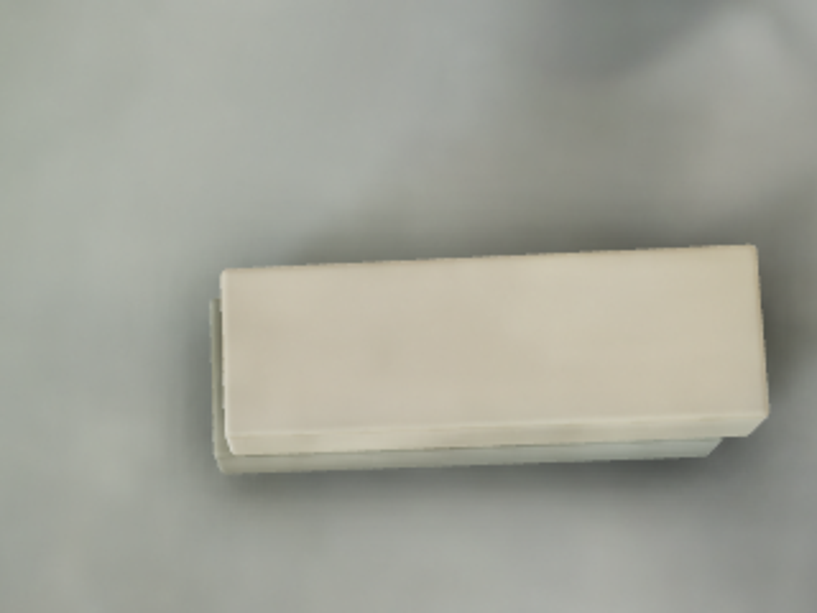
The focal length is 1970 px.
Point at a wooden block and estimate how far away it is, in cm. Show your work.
Pixel: (672, 343)
Opposite edges: (222, 364), (763, 339)
Size in the image = √((763 - 222)² + (364 - 339)²) = 542 px
True size ≈ 7.5 cm
Depth = focal length · true size / size in the image = 1970 · 7.5 / 542 = 27.3 cm
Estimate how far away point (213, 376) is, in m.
0.29
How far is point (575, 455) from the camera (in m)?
0.29
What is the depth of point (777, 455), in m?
0.30
